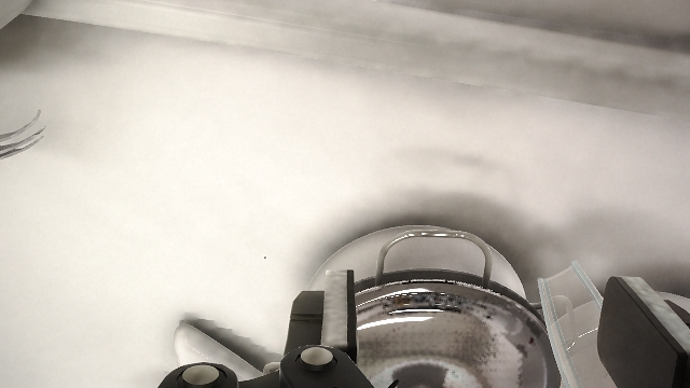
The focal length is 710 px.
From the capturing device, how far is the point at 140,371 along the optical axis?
31.6cm

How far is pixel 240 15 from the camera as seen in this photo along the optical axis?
7.57 inches

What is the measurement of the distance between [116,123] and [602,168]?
17.3 cm

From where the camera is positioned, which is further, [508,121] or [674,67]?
[508,121]

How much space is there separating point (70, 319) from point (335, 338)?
205 mm

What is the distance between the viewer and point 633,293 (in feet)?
0.50

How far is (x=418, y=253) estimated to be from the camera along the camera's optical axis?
251 mm

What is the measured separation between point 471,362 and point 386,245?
50 mm

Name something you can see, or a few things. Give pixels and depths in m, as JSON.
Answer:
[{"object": "steel colander", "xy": [377, 279], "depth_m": 0.234}]

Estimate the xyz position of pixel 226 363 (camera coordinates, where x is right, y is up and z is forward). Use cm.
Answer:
(-4.8, -6.9, 29.2)

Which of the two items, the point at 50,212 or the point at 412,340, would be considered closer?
the point at 412,340

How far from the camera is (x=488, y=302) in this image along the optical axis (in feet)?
0.76

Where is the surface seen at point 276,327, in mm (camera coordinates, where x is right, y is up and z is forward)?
(-29, -56, 301)

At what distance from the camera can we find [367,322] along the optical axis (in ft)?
0.76

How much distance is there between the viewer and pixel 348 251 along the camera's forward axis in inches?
10.46

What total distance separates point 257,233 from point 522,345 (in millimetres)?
106

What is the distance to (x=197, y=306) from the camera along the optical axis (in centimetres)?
29.5

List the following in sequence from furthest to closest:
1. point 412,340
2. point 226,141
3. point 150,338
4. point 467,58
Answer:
point 150,338 > point 226,141 > point 412,340 > point 467,58
